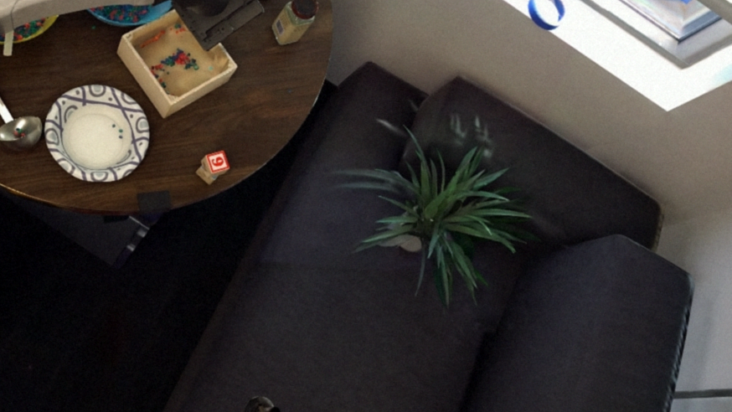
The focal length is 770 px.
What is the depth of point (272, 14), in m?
1.352
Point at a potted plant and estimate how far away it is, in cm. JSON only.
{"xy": [440, 226], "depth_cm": 185.8}
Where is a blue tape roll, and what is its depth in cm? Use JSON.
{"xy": [550, 26], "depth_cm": 180.5}
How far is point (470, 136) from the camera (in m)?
1.988
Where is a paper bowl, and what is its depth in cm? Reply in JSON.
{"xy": [90, 118], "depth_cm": 117.8}
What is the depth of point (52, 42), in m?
1.197
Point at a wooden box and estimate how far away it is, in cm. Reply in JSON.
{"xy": [169, 42], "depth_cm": 126.1}
